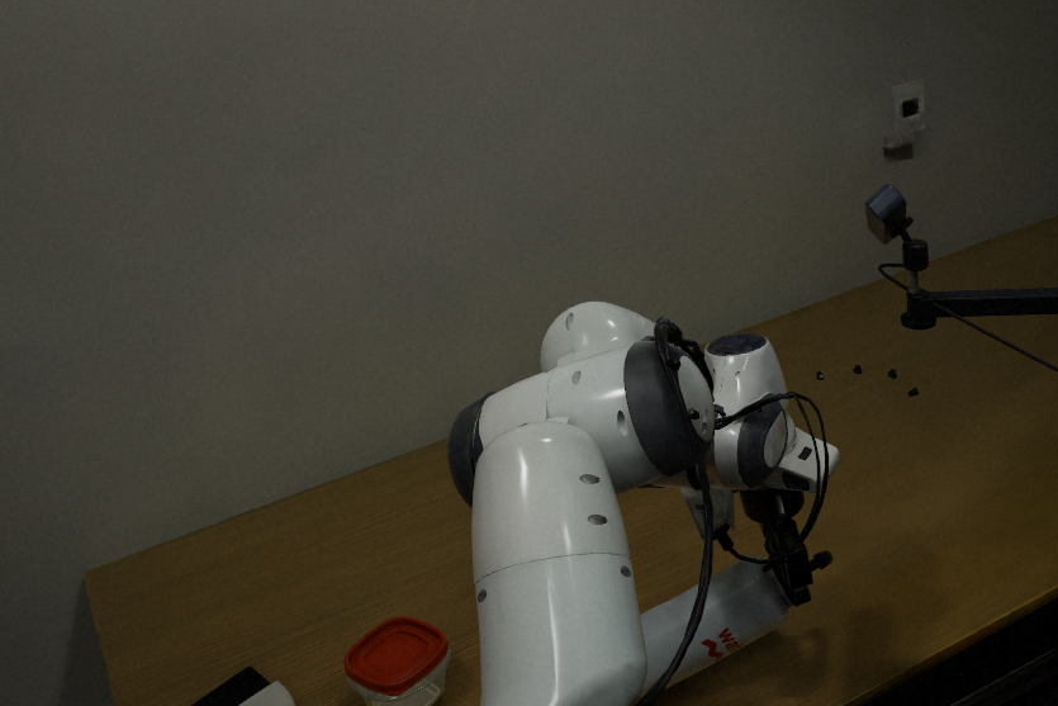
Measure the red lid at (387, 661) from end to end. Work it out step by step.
Actual size ≈ 11.3 cm
Endpoints: (360, 685), (430, 625)
Apparent size = √((430 - 360)² + (685 - 625)²) = 92 px
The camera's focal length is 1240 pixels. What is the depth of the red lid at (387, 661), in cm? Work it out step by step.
Distance = focal length × actual size / apparent size = 1240 × 11.3 / 92 = 152.3 cm
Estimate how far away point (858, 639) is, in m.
1.594
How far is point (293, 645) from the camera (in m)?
1.698
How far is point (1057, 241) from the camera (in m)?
2.677
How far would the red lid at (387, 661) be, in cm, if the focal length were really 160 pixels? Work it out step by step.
Distance = focal length × actual size / apparent size = 160 × 11.3 / 92 = 19.7 cm
